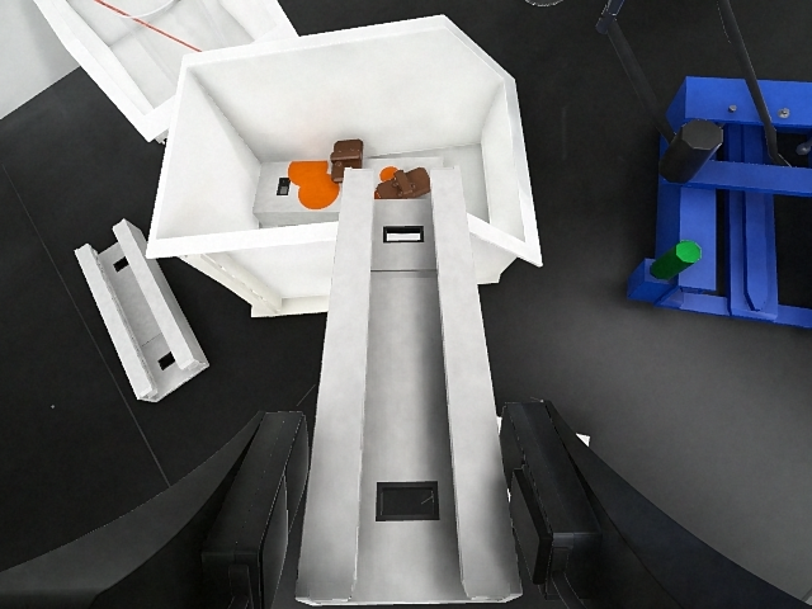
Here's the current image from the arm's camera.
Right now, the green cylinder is 20.7 centimeters from the gripper tips.
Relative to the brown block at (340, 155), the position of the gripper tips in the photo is lower.
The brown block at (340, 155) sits 27.1 centimeters from the gripper's fingertips.
